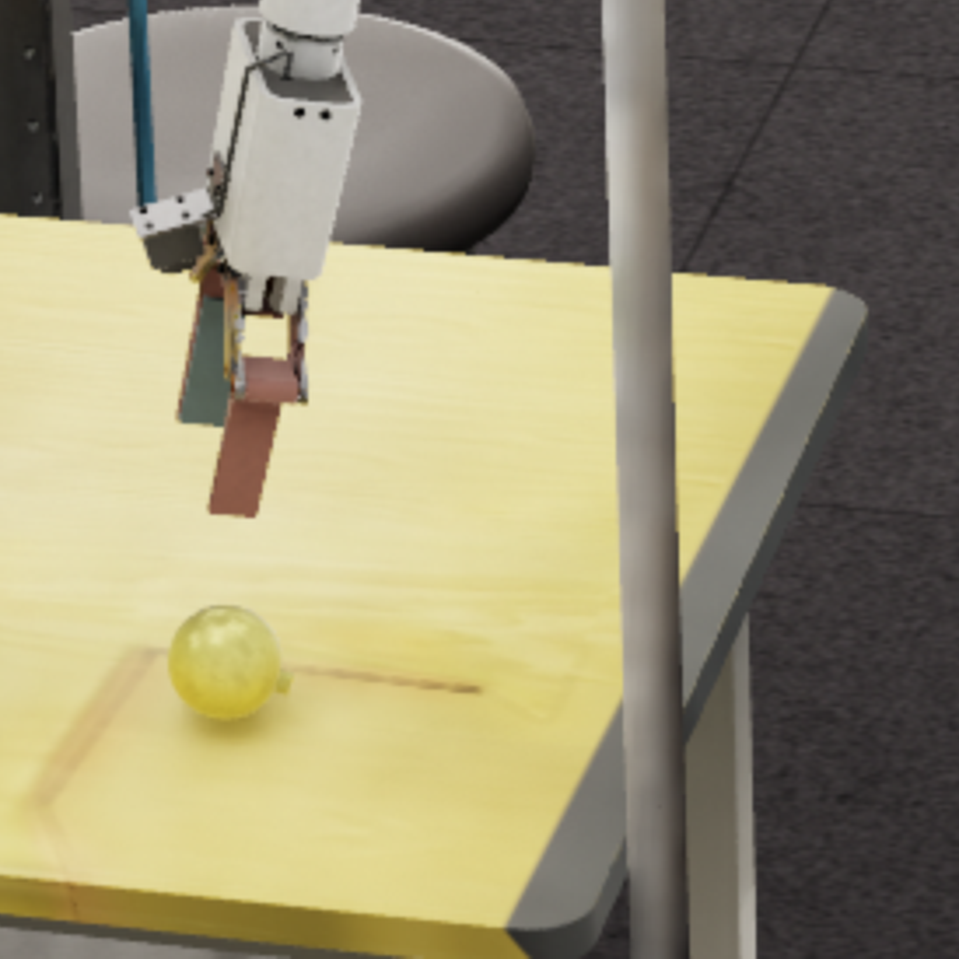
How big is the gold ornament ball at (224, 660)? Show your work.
True size: about 4.9 cm
Endpoints: (199, 611), (251, 713)
Size in the image = sqrt((251 - 199)^2 + (713 - 611)^2) = 114 px
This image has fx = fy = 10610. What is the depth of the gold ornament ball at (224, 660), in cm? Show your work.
Distance from the camera = focal length * true size / size in the image = 10610 * 4.9 / 114 = 456.0 cm
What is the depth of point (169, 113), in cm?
574.0
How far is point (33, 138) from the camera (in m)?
5.237
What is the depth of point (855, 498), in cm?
629.8
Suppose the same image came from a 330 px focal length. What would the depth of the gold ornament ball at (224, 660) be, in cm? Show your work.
Distance from the camera = focal length * true size / size in the image = 330 * 4.9 / 114 = 14.2 cm
